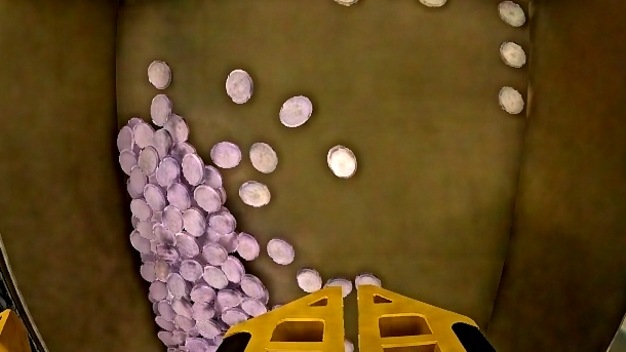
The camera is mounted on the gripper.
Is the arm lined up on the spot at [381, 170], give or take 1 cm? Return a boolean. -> false
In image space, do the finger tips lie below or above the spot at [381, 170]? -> below
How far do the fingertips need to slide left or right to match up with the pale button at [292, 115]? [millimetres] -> left: 19 mm
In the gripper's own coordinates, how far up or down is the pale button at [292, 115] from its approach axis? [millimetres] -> up: 41 mm
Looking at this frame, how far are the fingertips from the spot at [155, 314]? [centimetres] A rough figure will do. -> about 12 cm
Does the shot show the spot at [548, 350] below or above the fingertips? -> below
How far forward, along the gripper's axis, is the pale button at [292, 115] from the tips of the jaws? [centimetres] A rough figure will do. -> about 5 cm
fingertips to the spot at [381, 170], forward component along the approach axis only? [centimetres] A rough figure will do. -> about 4 cm
